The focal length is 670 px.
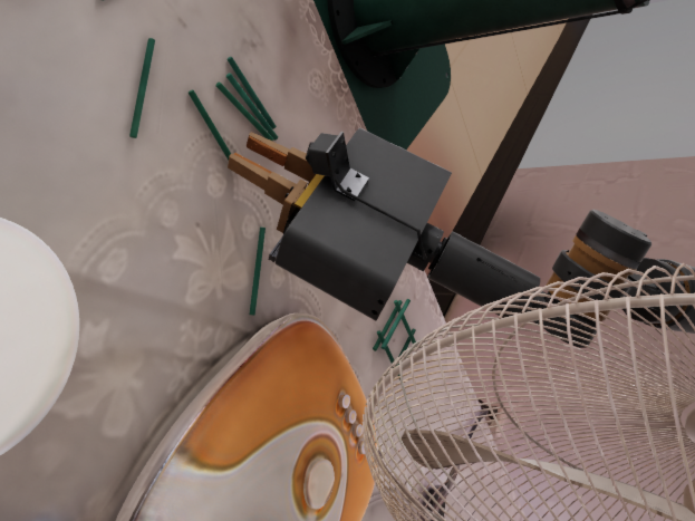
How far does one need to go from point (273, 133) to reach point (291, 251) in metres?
0.153

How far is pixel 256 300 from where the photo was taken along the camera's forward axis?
575mm

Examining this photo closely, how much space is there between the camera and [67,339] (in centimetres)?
30.6

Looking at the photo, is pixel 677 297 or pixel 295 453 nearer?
pixel 677 297

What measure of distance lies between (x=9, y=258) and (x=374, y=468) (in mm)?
251

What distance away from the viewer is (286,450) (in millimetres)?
536

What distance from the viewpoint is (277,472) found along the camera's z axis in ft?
1.731

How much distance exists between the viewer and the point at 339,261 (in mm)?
474

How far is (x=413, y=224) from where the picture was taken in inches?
19.88

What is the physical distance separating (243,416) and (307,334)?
9.7 centimetres

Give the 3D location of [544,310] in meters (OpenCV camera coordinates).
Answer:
(0.085, 0.021, 0.285)

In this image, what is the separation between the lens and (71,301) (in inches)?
12.08

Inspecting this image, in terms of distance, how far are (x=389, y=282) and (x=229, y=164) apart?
16.3 cm

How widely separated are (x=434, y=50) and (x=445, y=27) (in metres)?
0.324

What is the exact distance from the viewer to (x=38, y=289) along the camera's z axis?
293mm

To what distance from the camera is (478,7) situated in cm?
95.9

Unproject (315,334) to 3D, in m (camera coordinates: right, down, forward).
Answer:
(-0.026, 0.062, 0.586)

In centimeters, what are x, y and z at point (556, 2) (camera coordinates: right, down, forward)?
(29.7, -36.7, 90.5)

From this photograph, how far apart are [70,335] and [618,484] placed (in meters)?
0.317
